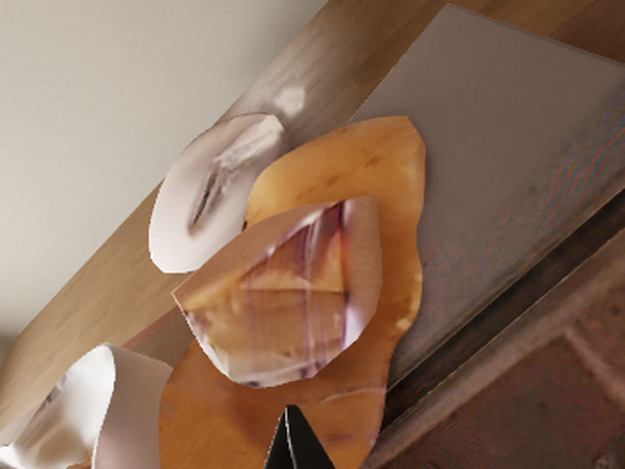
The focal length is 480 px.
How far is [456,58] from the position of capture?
14.78 inches

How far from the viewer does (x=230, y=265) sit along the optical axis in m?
0.38

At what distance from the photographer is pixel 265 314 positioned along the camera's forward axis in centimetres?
33.1

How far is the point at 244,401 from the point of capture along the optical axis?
0.33 meters

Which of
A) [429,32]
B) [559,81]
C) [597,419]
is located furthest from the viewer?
[429,32]

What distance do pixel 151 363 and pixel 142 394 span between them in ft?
0.19

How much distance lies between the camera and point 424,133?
1.204 ft

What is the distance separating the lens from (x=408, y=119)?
38.6 centimetres

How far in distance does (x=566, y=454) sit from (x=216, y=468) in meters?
0.20

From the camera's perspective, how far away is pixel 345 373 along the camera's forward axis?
1.035ft

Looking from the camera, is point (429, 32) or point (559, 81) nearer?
point (559, 81)

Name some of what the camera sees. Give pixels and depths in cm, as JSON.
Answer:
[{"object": "scale pan", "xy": [540, 118], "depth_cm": 30.2}, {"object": "small wrapped food", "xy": [252, 282], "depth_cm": 35.5}]

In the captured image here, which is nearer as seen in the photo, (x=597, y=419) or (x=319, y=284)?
(x=597, y=419)

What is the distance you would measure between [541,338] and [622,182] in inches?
3.56

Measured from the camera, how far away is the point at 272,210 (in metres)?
0.45

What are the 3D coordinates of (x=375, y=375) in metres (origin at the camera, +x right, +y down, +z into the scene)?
(0.038, 0.088, 0.302)

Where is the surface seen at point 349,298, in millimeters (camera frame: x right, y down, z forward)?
(22, 40, 301)

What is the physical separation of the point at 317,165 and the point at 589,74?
20.0 centimetres
